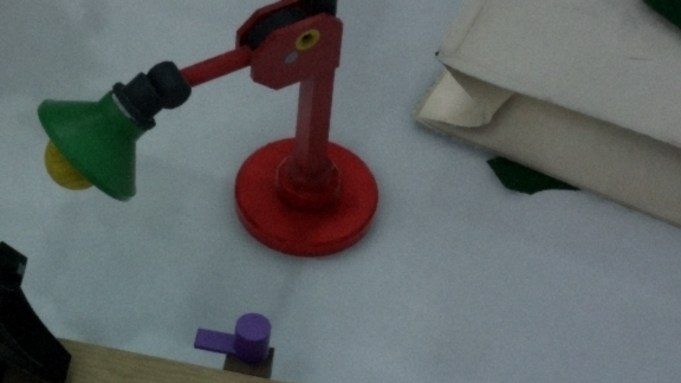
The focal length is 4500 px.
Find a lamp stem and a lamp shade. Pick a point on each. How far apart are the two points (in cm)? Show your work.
Lamp stem: at (277, 36), depth ≈ 258.6 cm
Lamp shade: at (84, 127), depth ≈ 257.5 cm
Difference in the image plane ≈ 12.3 cm
Depth difference = 258.6 - 257.5 = 1.1 cm
Total distance = √(difference in the image plane² + depth difference²) = √(12.3² + 1.1²) = 12.3 cm
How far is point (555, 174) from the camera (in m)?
2.770
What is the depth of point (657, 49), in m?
2.758
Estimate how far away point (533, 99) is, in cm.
276.9
